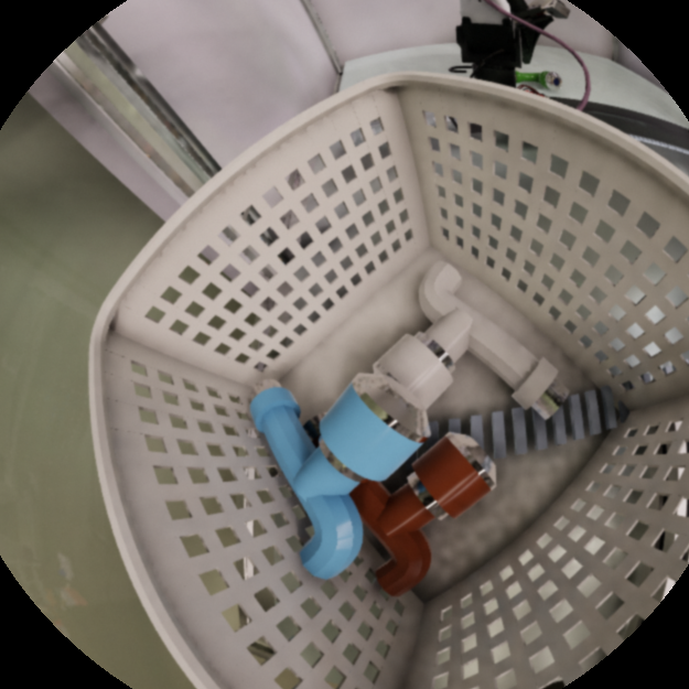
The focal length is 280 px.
**Question:** How far from the camera would you say the white tap at (427, 355) is? Tell me briefly.
**Answer:** The depth is 5.2 inches.

**Question:** If you stretched a string from the green water faucet at (518, 75) straight to the white tap at (427, 355), how long would it be? Tell me briefly.
**Answer:** Roughly 22.9 inches.

**Question:** Less than 8 inches between the lens and the green water faucet at (518, 75)? Return a boolean.
**Answer:** False

**Question:** Is the point at (571, 458) at less than 9.4 inches from the camera? Return a boolean.
**Answer:** True

